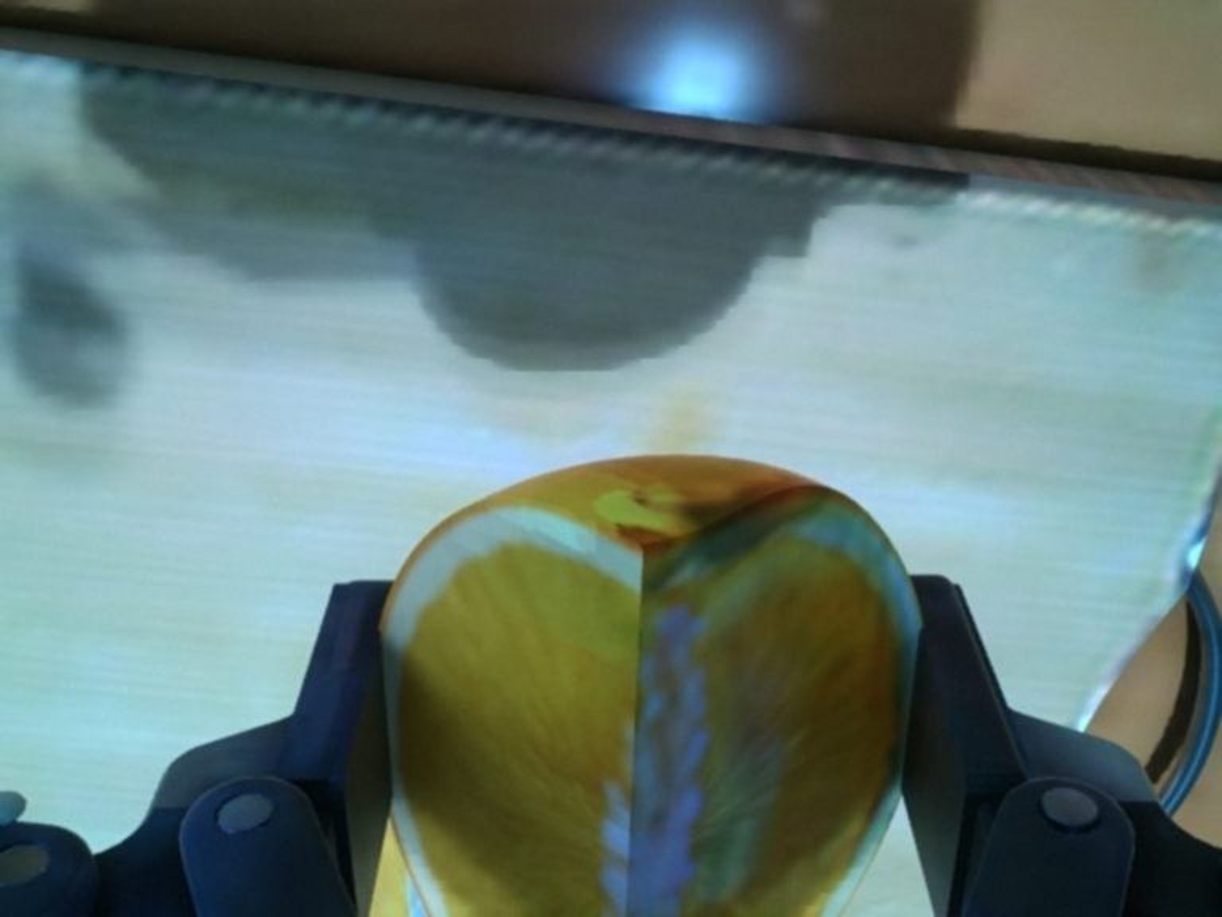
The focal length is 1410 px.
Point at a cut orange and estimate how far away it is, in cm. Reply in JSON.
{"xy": [648, 766], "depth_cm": 13.4}
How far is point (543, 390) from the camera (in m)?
0.26
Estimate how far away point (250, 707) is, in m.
0.29
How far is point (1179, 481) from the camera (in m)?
0.27
